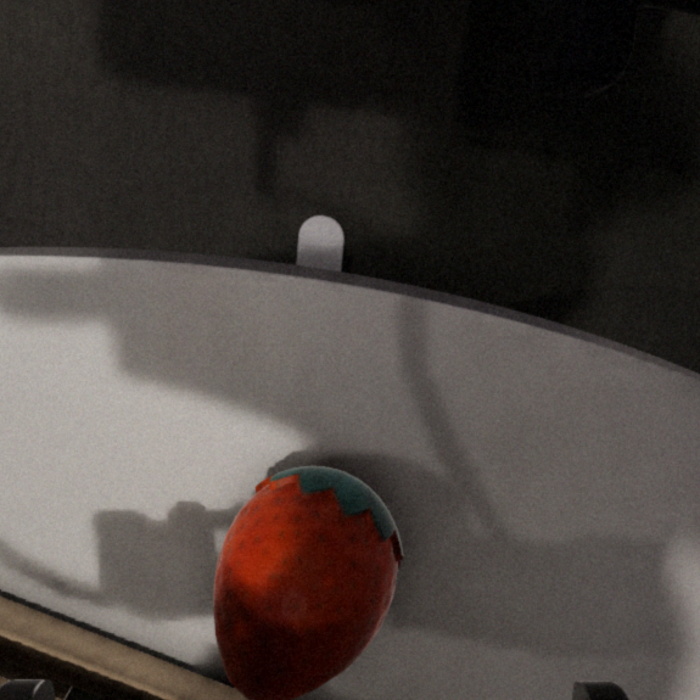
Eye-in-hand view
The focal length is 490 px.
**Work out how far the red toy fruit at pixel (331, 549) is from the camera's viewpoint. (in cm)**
10.8

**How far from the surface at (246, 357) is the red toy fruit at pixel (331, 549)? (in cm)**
5.2

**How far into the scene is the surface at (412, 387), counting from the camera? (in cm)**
13.3

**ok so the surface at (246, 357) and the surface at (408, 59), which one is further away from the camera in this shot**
surface at (408, 59)

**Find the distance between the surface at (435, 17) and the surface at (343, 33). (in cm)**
14.9

